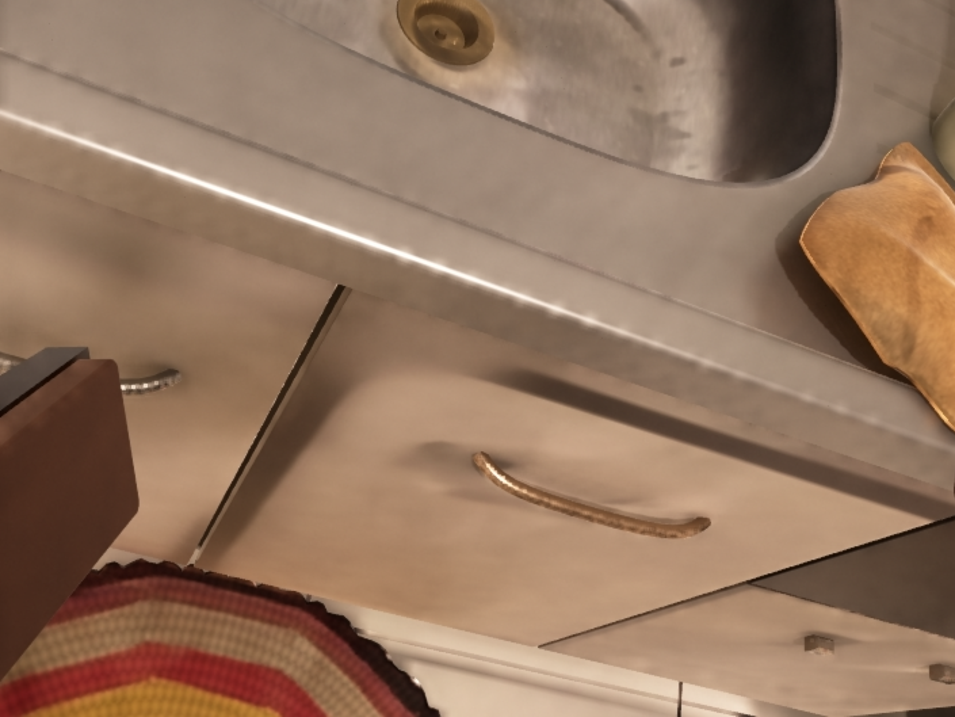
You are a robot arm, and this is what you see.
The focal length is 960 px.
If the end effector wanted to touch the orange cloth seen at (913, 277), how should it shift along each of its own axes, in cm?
The gripper should go 17.6 centimeters right, 7.7 centimeters down and 35.2 centimeters forward.
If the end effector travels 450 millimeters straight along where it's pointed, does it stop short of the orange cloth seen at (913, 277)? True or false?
False
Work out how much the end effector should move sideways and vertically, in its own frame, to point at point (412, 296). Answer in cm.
The sideways and vertical offset from the gripper's axis to point (412, 296) is 4.9 centimeters left and 6.9 centimeters down.
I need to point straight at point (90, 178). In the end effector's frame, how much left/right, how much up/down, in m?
To center point (90, 178) on the tool axis, the gripper moves 0.160 meters left and 0.018 meters down.
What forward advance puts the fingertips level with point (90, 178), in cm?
26.3 centimeters in the pointing direction.
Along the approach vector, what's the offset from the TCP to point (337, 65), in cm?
34.5 centimeters.
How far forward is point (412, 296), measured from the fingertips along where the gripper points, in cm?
28.9 centimeters along the approach axis.
